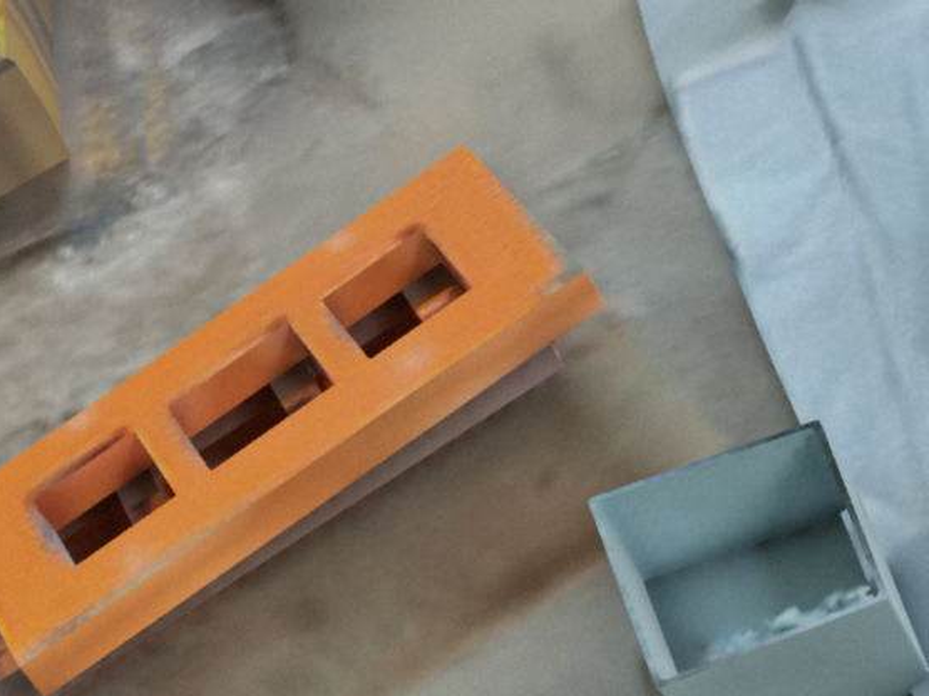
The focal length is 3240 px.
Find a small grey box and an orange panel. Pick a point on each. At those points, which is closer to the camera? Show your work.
Small grey box: at (782, 601), depth ~ 79.0 cm
Orange panel: at (452, 214), depth ~ 89.2 cm
Compare the depths: 79.0 < 89.2
Closer to the camera: small grey box
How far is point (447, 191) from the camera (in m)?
0.90
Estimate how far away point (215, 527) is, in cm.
84.6
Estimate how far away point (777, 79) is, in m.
0.93
